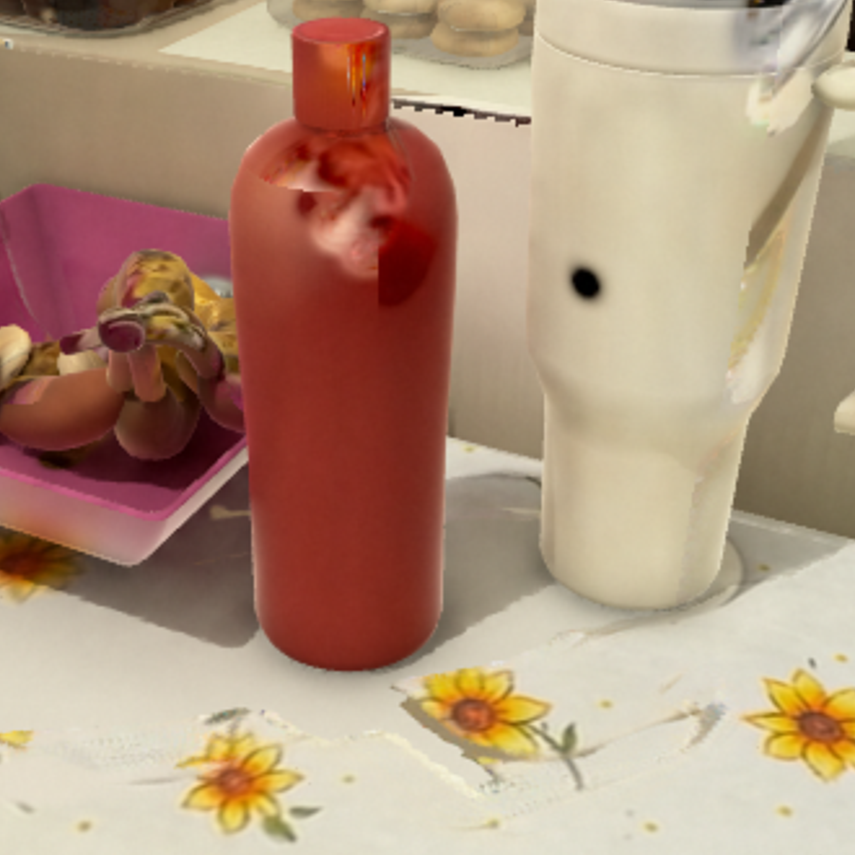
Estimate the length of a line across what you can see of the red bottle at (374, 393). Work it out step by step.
Actual size ≈ 7.3 cm
Edges: (241, 393), (448, 393)
Size in pixels = 448 - 241 = 207 px
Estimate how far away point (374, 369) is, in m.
0.47
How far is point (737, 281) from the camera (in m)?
0.48
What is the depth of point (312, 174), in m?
0.45
